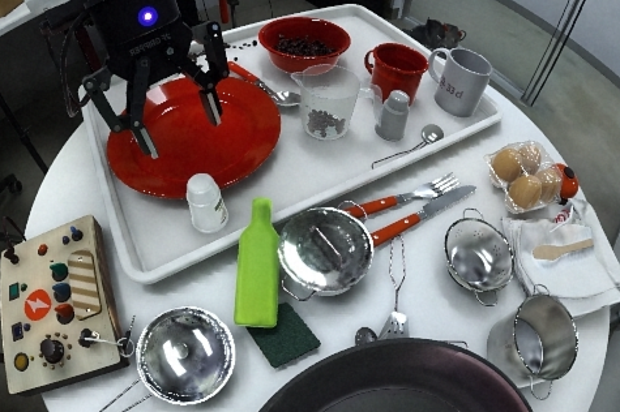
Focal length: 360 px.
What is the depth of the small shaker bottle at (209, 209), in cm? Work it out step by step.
Actual size ~ 3.8 cm
Endpoints: (192, 214), (224, 206)
Size in the image = sqrt((224 - 192)**2 + (214 - 206)**2) = 33 px
Depth = focal length * actual size / size in the image = 360 * 3.8 / 33 = 41.5 cm
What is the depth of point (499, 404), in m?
0.287
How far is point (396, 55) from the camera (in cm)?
53.3
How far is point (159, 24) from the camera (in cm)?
24.8
